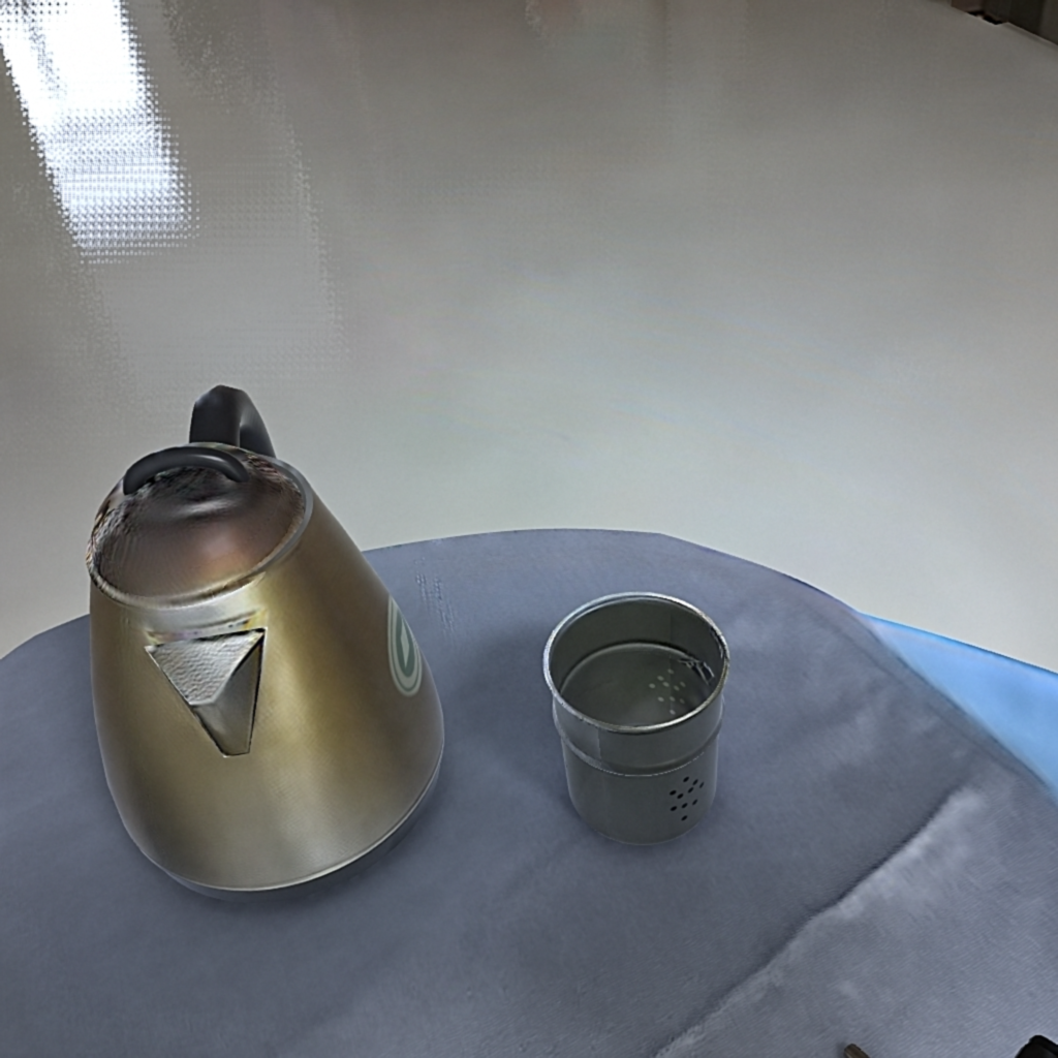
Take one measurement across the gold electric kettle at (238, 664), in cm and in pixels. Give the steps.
True span: about 15.4 cm
Opposite edges: (103, 762), (372, 568)
Span in pixels = sqrt((372 - 103)^2 + (762 - 568)^2) = 332 px
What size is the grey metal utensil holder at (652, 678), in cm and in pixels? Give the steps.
True span: about 12.4 cm
Opposite edges: (636, 592), (636, 844)
Span in pixels = 844 - 592 = 252 px
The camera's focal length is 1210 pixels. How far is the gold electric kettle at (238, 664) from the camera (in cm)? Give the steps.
Depth = focal length * true span / span in pixels = 1210 * 15.4 / 332 = 56.1 cm
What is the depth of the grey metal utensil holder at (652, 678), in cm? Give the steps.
Depth = focal length * true span / span in pixels = 1210 * 12.4 / 252 = 59.5 cm
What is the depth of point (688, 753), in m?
0.555
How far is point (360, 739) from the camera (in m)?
0.552
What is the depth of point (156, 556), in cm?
48.3
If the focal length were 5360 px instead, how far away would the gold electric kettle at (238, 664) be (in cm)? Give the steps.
Depth = focal length * true span / span in pixels = 5360 * 15.4 / 332 = 248.6 cm
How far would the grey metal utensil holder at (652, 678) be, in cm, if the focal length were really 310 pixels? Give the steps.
Depth = focal length * true span / span in pixels = 310 * 12.4 / 252 = 15.3 cm
